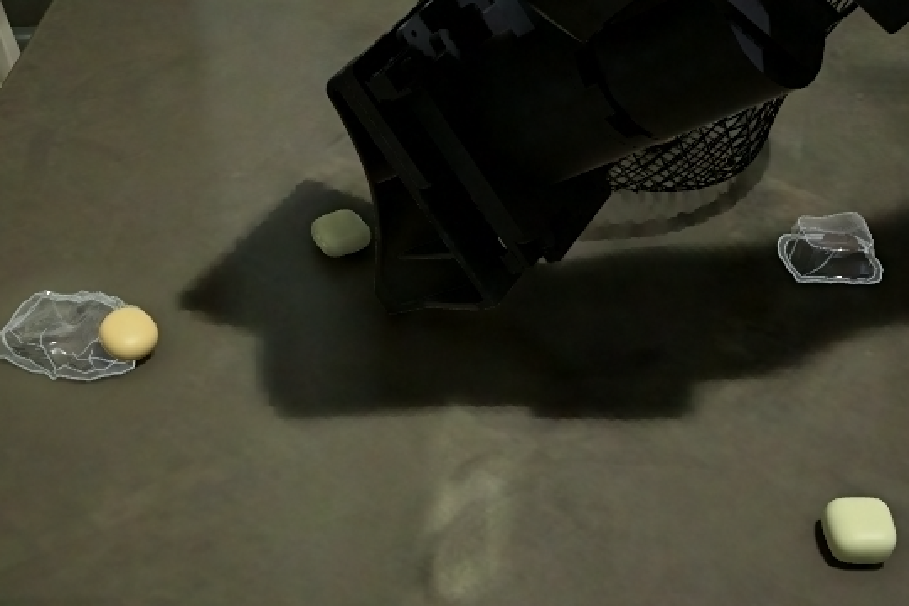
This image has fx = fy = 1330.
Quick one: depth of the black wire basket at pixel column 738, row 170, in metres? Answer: 0.59 meters
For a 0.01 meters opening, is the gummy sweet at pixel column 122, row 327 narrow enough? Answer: nope
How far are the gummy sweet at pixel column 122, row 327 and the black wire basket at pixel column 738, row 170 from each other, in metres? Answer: 0.28 meters
